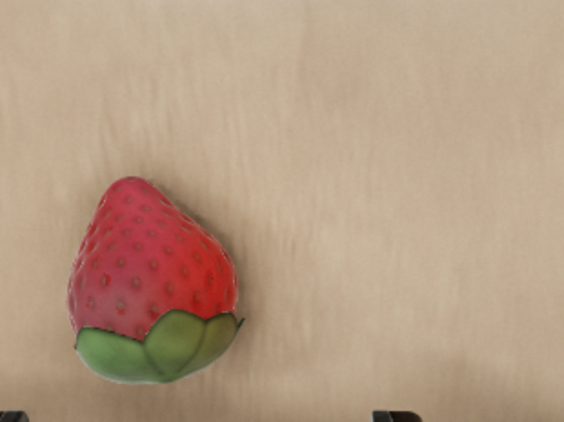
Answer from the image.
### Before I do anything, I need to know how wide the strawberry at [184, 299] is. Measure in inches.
approximately 1.3 inches

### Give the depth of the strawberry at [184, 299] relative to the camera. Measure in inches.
approximately 7.5 inches

